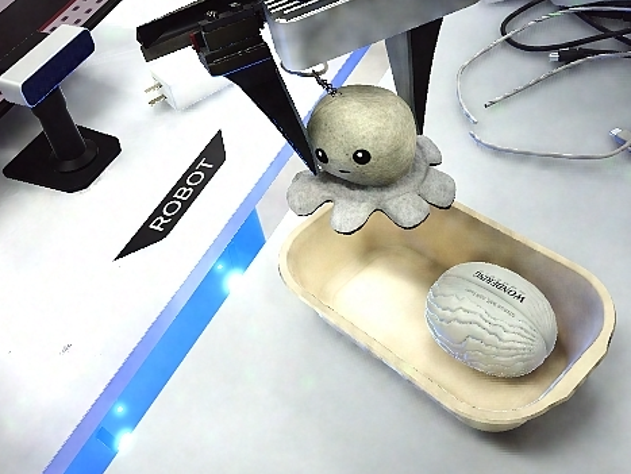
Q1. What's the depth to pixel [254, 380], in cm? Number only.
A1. 42.8

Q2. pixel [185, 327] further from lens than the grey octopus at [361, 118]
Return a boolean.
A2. true

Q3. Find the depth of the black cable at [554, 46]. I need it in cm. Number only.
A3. 59.3

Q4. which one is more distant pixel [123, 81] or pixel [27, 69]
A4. pixel [123, 81]

